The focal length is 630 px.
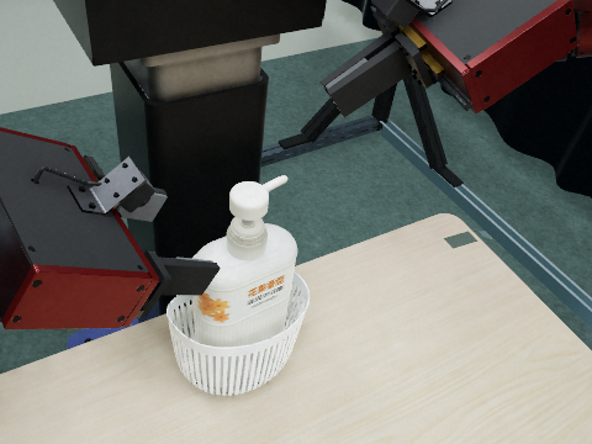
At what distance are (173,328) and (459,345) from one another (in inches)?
13.28

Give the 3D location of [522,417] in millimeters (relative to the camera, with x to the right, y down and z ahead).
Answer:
(244, 211, 673)

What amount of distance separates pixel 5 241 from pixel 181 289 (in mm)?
136

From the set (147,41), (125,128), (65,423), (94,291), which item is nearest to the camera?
(94,291)

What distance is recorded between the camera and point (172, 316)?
2.060ft

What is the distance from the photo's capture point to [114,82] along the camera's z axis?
0.844 m

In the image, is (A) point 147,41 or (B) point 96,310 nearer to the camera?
(B) point 96,310

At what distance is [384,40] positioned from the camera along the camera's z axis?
0.464 m

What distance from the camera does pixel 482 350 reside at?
0.730 metres

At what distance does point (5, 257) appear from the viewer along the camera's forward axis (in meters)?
0.358

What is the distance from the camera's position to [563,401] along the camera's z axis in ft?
2.272

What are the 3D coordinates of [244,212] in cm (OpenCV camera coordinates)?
(-4.1, -0.7, 50.9)

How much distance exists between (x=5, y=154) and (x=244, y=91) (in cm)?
41.6

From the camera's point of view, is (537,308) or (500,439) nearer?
(500,439)

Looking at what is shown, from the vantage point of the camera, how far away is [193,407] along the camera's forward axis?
25.30 inches

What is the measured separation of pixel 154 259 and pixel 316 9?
1.475ft

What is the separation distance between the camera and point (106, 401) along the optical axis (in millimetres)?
638
